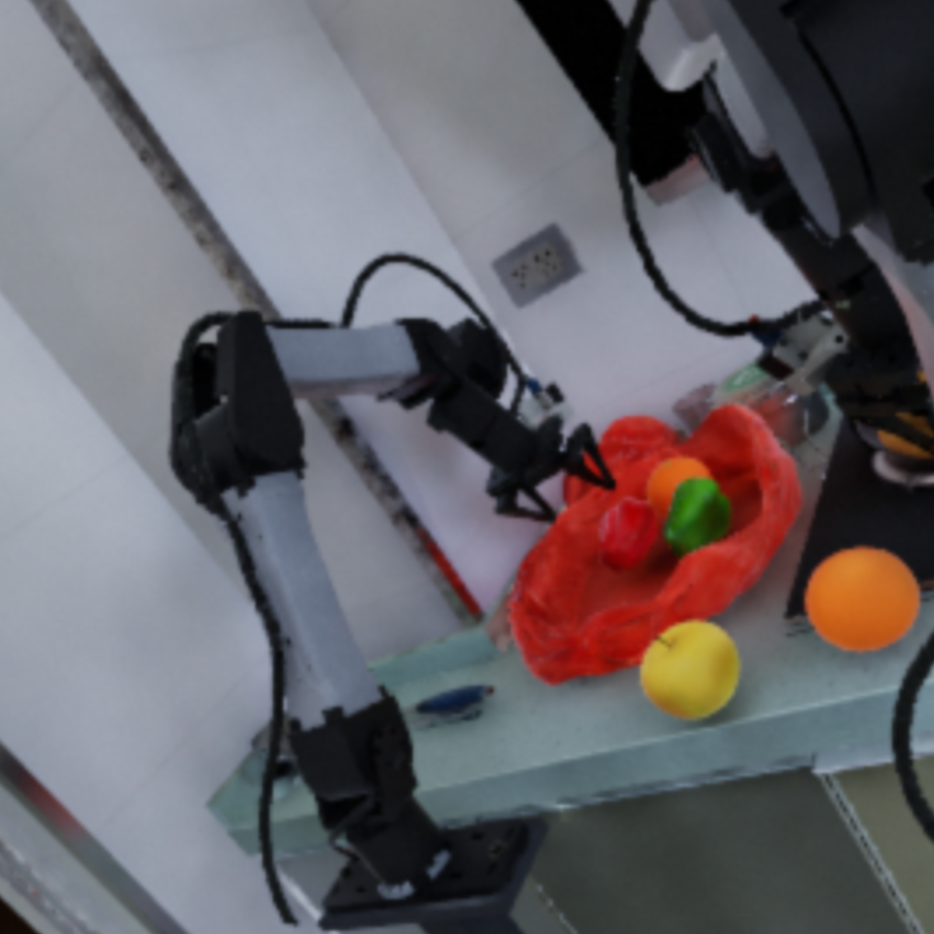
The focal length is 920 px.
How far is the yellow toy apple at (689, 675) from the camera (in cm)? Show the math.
True size ≈ 7.5 cm
Opposite edges: (689, 623), (689, 720)
Size in the image = 720 - 623 = 97 px
Distance from the camera = focal length · true size / size in the image = 920 · 7.5 / 97 = 71.1 cm
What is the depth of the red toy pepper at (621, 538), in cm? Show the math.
True size ≈ 8.4 cm
Opposite edges: (601, 559), (653, 507)
Size in the image = √((653 - 601)² + (559 - 507)²) = 74 px
Distance from the camera = focal length · true size / size in the image = 920 · 8.4 / 74 = 104.4 cm
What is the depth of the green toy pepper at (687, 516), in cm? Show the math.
True size ≈ 7.3 cm
Opposite edges: (665, 528), (727, 497)
Size in the image = √((727 - 665)² + (528 - 497)²) = 69 px
Distance from the camera = focal length · true size / size in the image = 920 · 7.3 / 69 = 97.3 cm
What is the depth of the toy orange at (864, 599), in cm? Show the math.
True size ≈ 7.8 cm
Opposite edges: (805, 599), (919, 599)
Size in the image = 919 - 805 = 114 px
Distance from the camera = focal length · true size / size in the image = 920 · 7.8 / 114 = 62.9 cm
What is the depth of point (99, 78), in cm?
85.6
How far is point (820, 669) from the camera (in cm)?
70.7
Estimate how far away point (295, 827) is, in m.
1.034
